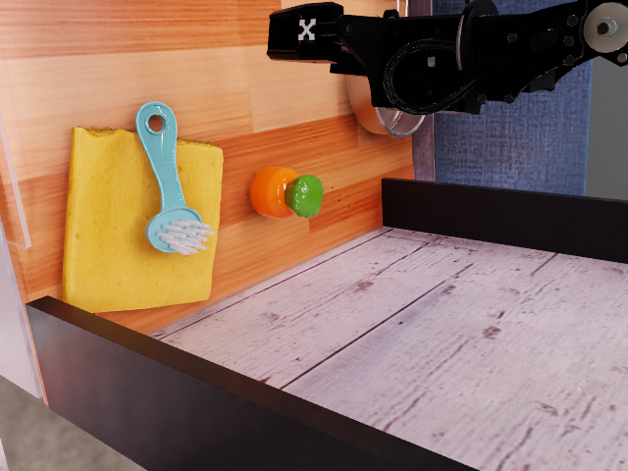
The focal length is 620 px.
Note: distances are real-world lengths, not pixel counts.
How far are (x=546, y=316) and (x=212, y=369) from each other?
0.23 meters

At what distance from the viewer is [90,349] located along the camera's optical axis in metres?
0.31

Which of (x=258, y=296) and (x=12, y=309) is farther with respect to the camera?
(x=258, y=296)

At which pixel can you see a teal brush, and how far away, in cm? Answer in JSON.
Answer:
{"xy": [159, 149], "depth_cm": 39.0}

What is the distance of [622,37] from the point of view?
0.25 m

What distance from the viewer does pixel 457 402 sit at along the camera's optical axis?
311 millimetres

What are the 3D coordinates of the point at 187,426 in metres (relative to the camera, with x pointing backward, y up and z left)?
(-0.267, -0.082, 0.054)

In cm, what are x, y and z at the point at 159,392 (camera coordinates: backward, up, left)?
(-27.5, -7.0, 6.9)

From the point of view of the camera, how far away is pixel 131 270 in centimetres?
38.8

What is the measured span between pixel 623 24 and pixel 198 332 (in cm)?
30.0

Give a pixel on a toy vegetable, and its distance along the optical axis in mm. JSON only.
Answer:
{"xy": [283, 197], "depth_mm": 452}

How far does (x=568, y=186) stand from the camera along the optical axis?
54.7 centimetres

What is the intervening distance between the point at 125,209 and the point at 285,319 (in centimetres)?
12.8

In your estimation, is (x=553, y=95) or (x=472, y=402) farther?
(x=553, y=95)

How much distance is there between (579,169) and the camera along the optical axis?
1.761 feet

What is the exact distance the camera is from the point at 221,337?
0.40 metres

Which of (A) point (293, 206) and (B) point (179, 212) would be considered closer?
(B) point (179, 212)

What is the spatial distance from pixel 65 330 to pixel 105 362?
0.04 meters

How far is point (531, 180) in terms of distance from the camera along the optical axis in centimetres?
56.7
